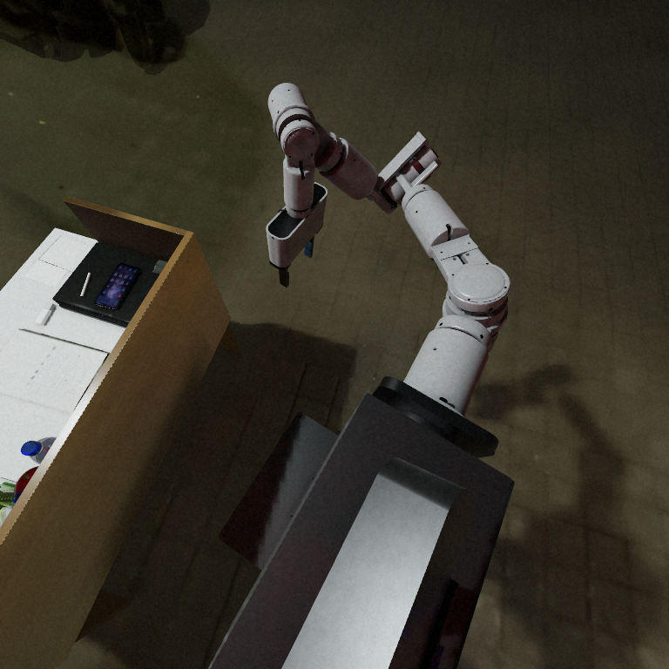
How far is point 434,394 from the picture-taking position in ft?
1.398

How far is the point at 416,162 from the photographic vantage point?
2.116ft

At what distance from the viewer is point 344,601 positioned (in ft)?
0.498

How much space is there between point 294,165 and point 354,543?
52.5 cm

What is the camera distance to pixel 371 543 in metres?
0.162

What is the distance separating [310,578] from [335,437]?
46.97 inches

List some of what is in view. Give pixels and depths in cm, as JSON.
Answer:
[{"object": "smartphone", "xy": [114, 299], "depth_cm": 104.7}]

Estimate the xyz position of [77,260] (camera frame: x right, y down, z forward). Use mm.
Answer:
(-889, -257, 1146)

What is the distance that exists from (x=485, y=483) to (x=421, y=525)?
224 mm

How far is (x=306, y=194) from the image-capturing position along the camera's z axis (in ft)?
1.865

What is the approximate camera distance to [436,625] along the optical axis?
16.4 cm

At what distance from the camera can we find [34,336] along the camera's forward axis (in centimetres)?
101.6

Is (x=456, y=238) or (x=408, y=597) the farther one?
(x=456, y=238)

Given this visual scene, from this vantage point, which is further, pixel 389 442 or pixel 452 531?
pixel 389 442

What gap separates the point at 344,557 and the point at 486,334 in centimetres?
39.9

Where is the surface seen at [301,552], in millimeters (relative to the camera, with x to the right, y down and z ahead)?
(-30, 199, 302)

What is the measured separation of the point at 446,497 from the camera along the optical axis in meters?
0.161

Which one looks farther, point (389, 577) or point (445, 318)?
point (445, 318)
